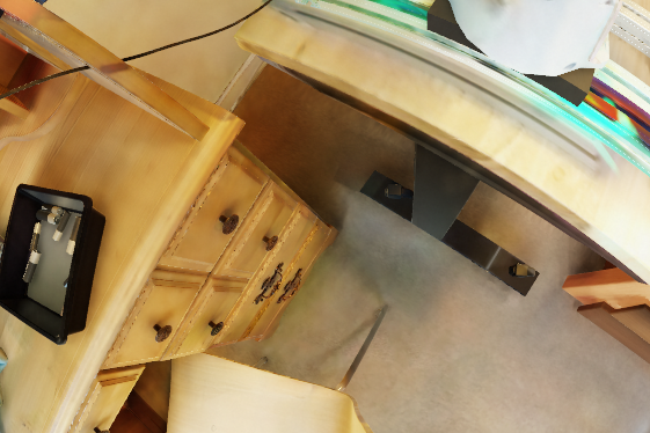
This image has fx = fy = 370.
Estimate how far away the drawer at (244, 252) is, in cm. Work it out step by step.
Physical size ≈ 34.6 cm
Edge pixels: (180, 356), (284, 191)
Apparent size = sqrt((284 - 180)^2 + (356 - 191)^2) = 195 px
Distance = focal length * physical size / apparent size = 370 * 34.6 / 195 = 65.7 cm
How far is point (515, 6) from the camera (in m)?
0.208
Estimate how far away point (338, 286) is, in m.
1.088
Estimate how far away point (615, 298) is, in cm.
61.0
